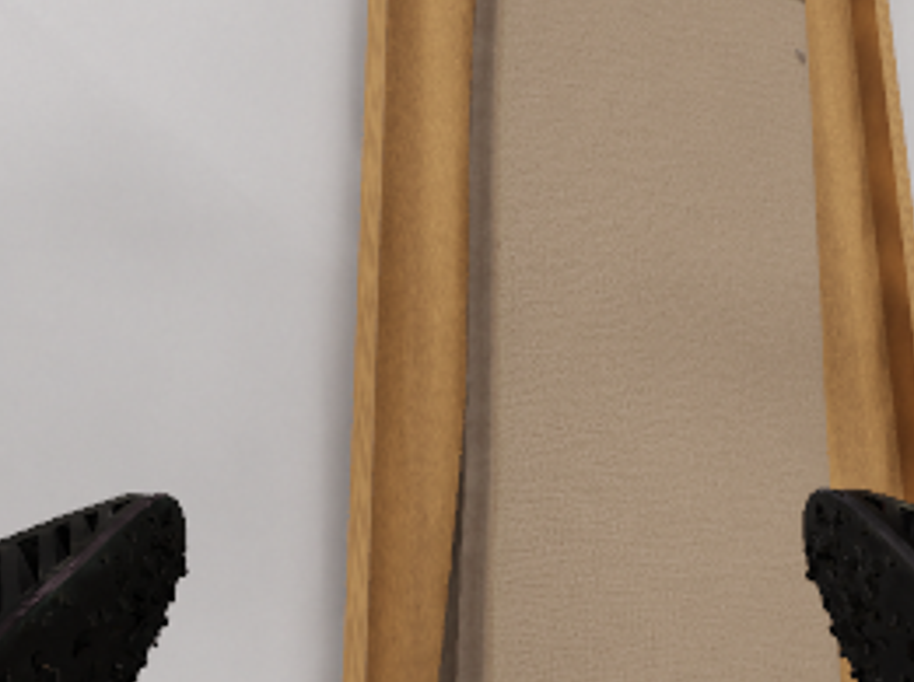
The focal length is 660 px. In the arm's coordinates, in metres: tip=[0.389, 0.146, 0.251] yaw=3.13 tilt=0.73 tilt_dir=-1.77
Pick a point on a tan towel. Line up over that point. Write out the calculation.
Tan towel: pixel (586, 508)
Going straight down, the gripper lands at: (418, 477)
Offset right in the picture ≈ 0.067 m
Offset up in the picture ≈ -0.013 m
Picture right, in the arm's axes = (cos(yaw), sin(yaw)) = (cos(3.13), sin(3.13)) = (-1.000, 0.012)
Picture up, in the arm's axes = (-sin(yaw), cos(yaw)) = (-0.012, -1.000)
Move = offset right × picture right + offset up × picture up = 0.067 × (-1.000, 0.012) + (-0.013) × (-0.012, -1.000) = (-0.067, 0.014) m
New position = tip + move = (0.389, 0.146) + (-0.067, 0.014) = (0.322, 0.160) m
Distance to move = √((-0.067)² + 0.014²) = 0.068 m
Lined up to begin with (within 0.02 m)? 0.068 ≥ 0.02, so no
